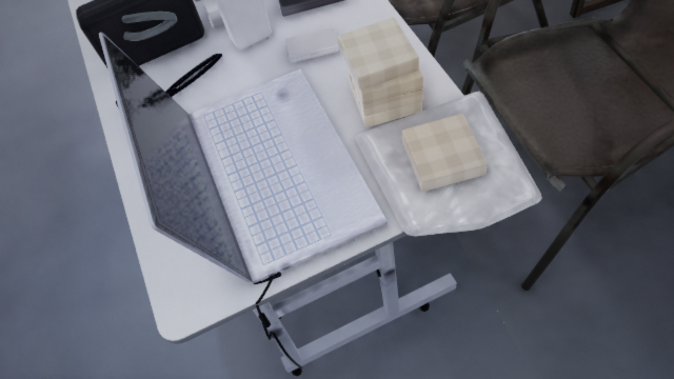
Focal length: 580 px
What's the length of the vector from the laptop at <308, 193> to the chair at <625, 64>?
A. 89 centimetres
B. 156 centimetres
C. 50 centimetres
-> A
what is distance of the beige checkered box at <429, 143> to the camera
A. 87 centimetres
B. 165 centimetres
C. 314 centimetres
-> A
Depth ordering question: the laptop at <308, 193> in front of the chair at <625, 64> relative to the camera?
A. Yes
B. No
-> A
